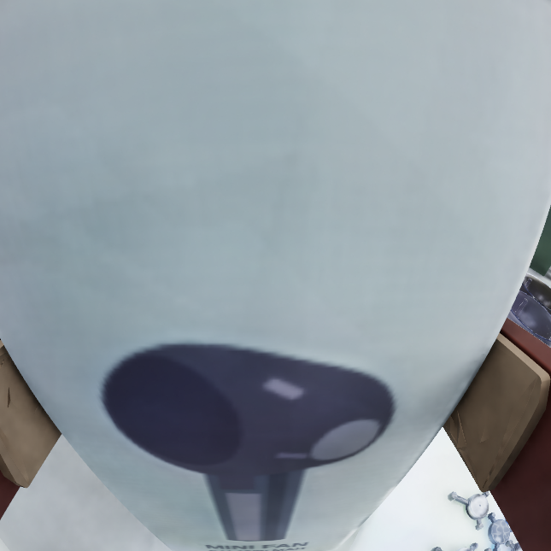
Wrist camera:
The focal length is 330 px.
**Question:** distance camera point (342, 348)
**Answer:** It's roughly 38 millimetres from the lens.

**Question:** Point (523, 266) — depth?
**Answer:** The camera is 33 millimetres from point (523, 266).

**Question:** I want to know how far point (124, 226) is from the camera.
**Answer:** It's roughly 28 millimetres from the lens.

